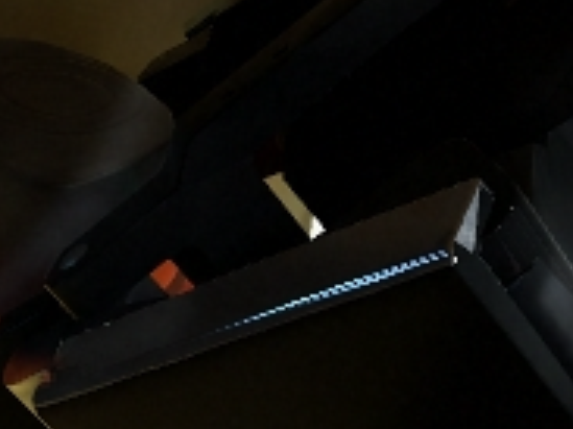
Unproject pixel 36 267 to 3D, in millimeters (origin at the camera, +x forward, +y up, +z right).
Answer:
(161, -8, -38)

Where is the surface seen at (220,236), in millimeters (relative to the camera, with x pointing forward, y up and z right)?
(141, -3, -9)

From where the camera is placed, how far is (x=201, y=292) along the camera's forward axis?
117mm

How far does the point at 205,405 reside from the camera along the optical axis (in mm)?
114

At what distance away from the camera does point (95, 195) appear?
157 millimetres

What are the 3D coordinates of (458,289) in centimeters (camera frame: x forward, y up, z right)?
(9.5, -0.6, 1.5)

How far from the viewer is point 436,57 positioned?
5.43 inches

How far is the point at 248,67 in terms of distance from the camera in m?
0.143

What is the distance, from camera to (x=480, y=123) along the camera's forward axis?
12.2 centimetres

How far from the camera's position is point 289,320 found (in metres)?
0.103

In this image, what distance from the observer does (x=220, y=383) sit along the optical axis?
0.366ft

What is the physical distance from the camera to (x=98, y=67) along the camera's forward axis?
18.4cm
